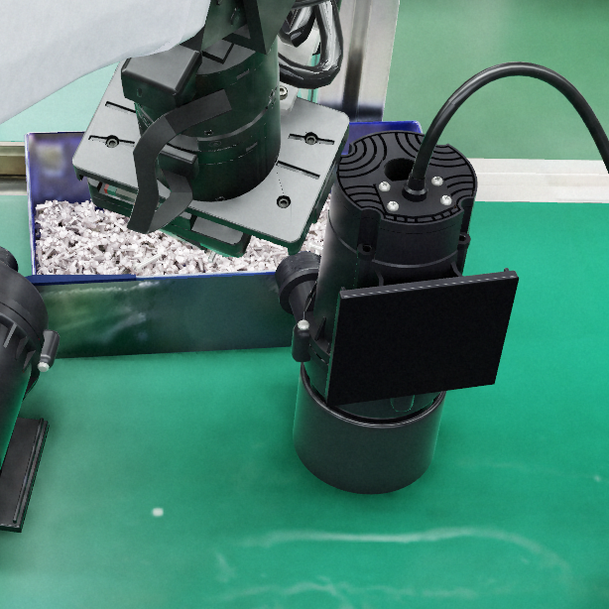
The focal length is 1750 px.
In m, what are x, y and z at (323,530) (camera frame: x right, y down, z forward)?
(0.010, 0.112, 0.868)

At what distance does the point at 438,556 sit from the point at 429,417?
69 mm

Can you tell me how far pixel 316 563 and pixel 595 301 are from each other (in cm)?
25.3

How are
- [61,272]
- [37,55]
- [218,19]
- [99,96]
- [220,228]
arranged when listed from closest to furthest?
1. [37,55]
2. [218,19]
3. [220,228]
4. [61,272]
5. [99,96]

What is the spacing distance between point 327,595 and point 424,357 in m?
0.129

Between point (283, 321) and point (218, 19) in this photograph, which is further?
point (283, 321)

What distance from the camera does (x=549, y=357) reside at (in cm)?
96.6

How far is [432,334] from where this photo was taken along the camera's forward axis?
2.596ft

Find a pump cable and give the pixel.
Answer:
(508, 68)

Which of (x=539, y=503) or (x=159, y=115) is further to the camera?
(x=539, y=503)

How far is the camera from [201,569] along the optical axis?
2.773 ft

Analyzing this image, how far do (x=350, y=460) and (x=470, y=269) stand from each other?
18.8 cm

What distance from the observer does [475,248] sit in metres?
1.025

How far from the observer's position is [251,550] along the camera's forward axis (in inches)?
33.68

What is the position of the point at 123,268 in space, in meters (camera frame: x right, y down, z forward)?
(-0.100, -0.020, 0.968)

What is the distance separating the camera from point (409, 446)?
86.7cm

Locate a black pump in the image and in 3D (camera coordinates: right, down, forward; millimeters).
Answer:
(381, 345), at (35, 18, 788)

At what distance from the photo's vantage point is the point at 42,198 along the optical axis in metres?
1.006

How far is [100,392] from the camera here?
92.1 centimetres
